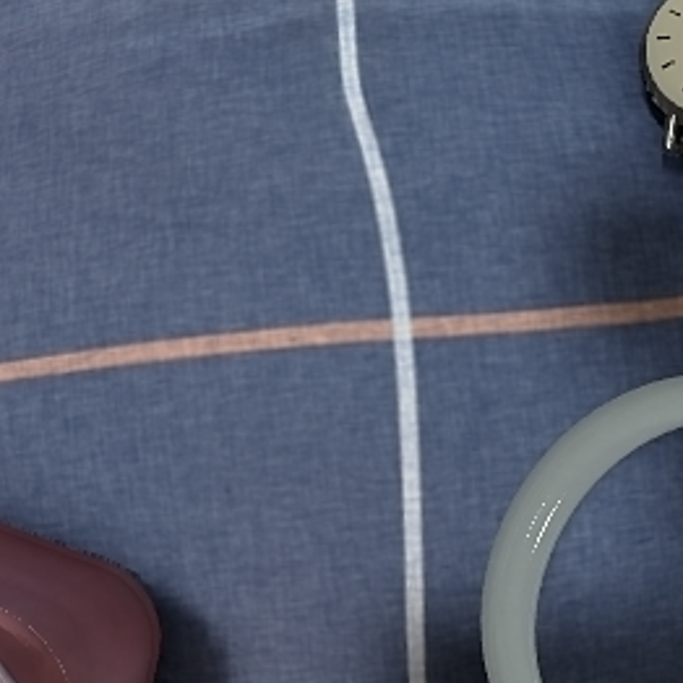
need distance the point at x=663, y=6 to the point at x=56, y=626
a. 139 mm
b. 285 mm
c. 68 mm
a.
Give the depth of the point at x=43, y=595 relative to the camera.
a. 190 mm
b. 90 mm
b.
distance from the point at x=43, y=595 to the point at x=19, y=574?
8 mm
